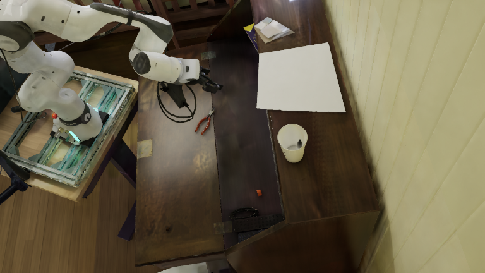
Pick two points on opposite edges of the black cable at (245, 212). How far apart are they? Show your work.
Real size ≈ 10.3 cm
Edge pixels: (229, 215), (258, 210)
Size in the image = sqrt((258 - 229)^2 + (215 - 210)^2) = 29 px
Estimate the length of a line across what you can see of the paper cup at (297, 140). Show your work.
Real size ≈ 8.7 cm
Edge pixels: (281, 148), (307, 136)
Size in the image = sqrt((307 - 281)^2 + (148 - 136)^2) = 29 px
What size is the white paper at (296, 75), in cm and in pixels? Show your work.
Real size ≈ 27.3 cm
Edge pixels: (258, 75), (337, 77)
Size in the image = sqrt((337 - 258)^2 + (77 - 75)^2) = 79 px
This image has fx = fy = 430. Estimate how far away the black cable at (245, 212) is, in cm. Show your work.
Depth = focal length * real size / size in the image = 430 * 10.3 / 29 = 152.7 cm
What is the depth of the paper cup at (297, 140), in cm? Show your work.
Depth = focal length * real size / size in the image = 430 * 8.7 / 29 = 129.0 cm
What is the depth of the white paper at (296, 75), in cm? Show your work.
Depth = focal length * real size / size in the image = 430 * 27.3 / 79 = 148.6 cm
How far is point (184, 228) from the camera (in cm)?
157.7
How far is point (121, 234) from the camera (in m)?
2.31
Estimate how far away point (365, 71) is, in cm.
123.9
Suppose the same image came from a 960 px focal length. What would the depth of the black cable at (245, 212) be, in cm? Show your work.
Depth = focal length * real size / size in the image = 960 * 10.3 / 29 = 341.0 cm
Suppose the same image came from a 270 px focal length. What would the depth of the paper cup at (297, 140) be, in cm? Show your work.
Depth = focal length * real size / size in the image = 270 * 8.7 / 29 = 81.0 cm
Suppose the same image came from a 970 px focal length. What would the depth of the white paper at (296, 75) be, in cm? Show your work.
Depth = focal length * real size / size in the image = 970 * 27.3 / 79 = 335.2 cm
